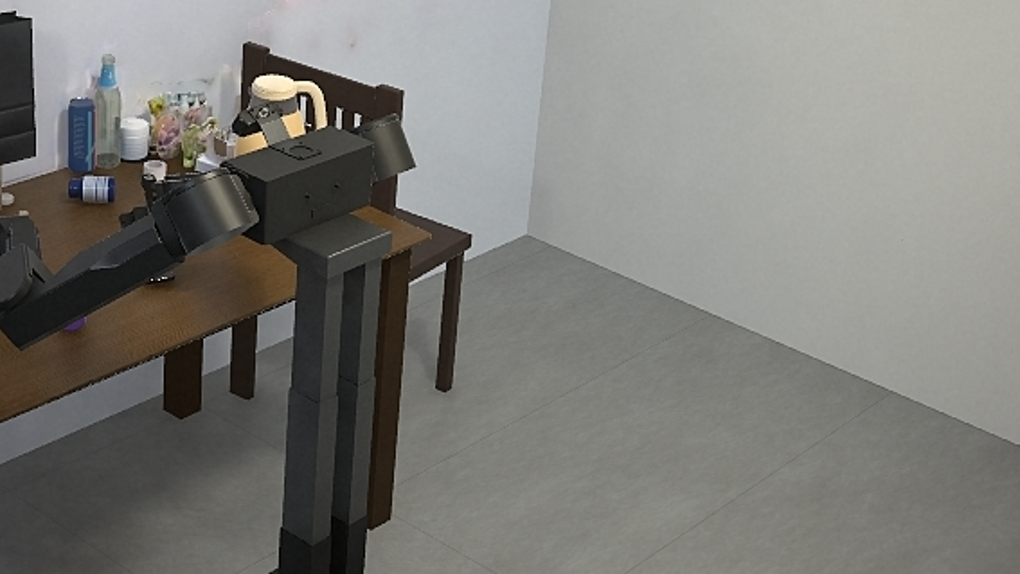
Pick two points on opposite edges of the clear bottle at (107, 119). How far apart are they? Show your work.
Real size ≈ 27.5 cm
Edges: (107, 54), (107, 169)
Size in the image = 169 − 54 = 115 px
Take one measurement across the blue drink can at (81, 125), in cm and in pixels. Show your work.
Real size ≈ 17.3 cm
Edges: (81, 97), (81, 172)
Size in the image = 172 − 97 = 75 px
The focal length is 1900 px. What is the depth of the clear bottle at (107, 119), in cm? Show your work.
Distance = focal length × real size / size in the image = 1900 × 27.5 / 115 = 454.3 cm
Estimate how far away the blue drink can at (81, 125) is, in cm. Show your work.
Distance = focal length × real size / size in the image = 1900 × 17.3 / 75 = 438.3 cm
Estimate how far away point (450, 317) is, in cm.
497.3
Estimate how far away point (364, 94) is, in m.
4.442
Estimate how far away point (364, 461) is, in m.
3.390
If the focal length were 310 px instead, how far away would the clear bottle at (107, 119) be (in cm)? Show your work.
Distance = focal length × real size / size in the image = 310 × 27.5 / 115 = 74.1 cm
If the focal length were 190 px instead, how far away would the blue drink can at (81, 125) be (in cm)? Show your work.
Distance = focal length × real size / size in the image = 190 × 17.3 / 75 = 43.8 cm
